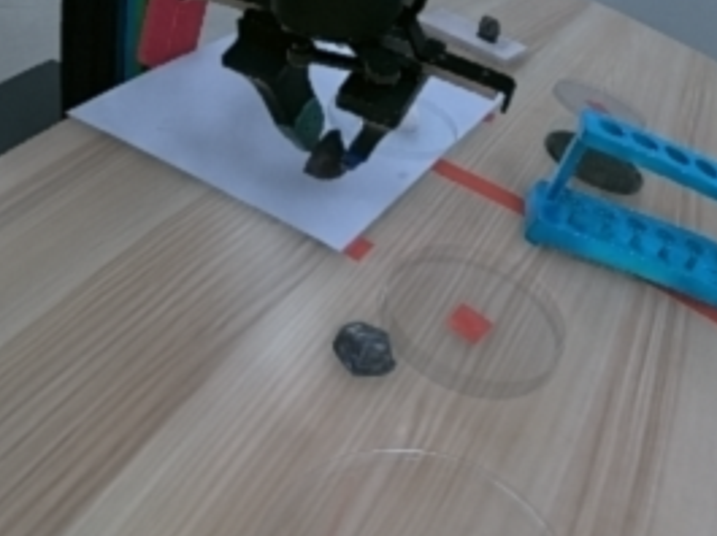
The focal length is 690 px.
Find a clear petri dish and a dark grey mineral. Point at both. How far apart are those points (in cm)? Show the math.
Clear petri dish: pixel (461, 345), depth ≈ 32.9 cm
Dark grey mineral: pixel (358, 347), depth ≈ 29.9 cm
Offset across the image ≈ 5.0 cm
Depth offset = 32.9 − 29.9 = 3.0 cm
Straight-line distance = √(offset across the image² + depth offset²) = √(5.0² + 3.0²) = 5.8 cm
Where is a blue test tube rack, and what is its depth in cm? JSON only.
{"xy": [691, 266], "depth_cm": 39.8}
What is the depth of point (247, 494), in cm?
25.5
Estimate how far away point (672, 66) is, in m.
0.759
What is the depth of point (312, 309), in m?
0.329
